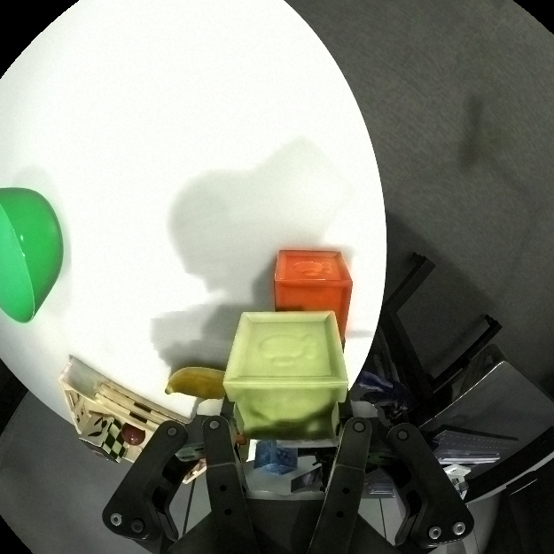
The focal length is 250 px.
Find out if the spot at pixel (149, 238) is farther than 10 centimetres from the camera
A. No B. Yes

B. Yes

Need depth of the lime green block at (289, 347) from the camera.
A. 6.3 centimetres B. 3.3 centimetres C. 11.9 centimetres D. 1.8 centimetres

C. 11.9 centimetres

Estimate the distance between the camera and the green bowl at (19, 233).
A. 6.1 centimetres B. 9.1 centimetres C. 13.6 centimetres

C. 13.6 centimetres

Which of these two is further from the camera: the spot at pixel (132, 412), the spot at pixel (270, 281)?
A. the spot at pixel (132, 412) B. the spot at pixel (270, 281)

A. the spot at pixel (132, 412)

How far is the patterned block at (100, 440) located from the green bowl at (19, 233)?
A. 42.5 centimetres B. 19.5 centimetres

A. 42.5 centimetres

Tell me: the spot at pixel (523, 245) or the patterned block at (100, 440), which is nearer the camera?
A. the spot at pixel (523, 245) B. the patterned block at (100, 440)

B. the patterned block at (100, 440)

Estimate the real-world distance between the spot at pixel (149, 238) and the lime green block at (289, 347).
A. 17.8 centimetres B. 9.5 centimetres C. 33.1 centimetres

A. 17.8 centimetres

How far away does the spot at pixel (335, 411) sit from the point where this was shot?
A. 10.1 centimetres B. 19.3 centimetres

A. 10.1 centimetres

